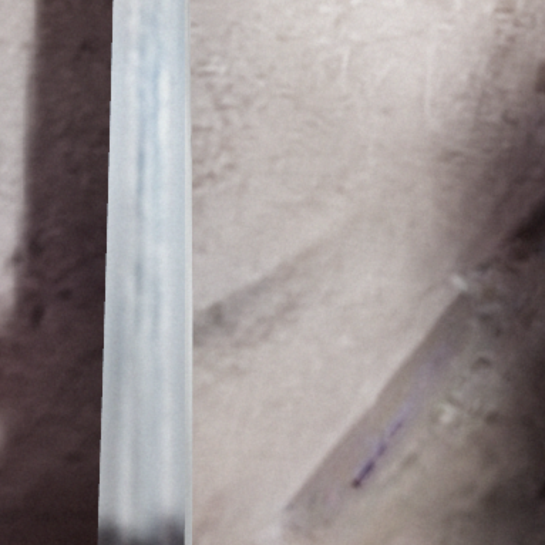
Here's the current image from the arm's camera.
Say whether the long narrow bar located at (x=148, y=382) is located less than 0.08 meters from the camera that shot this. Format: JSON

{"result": false}

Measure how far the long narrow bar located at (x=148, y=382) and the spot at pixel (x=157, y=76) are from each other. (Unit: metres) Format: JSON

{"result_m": 0.065}

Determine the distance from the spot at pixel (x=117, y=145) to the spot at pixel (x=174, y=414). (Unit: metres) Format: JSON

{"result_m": 0.056}

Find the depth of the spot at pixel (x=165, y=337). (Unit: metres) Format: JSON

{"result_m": 0.157}

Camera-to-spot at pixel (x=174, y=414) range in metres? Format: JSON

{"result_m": 0.154}

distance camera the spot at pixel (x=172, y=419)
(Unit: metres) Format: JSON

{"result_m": 0.154}

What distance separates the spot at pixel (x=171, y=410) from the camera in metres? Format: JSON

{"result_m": 0.154}

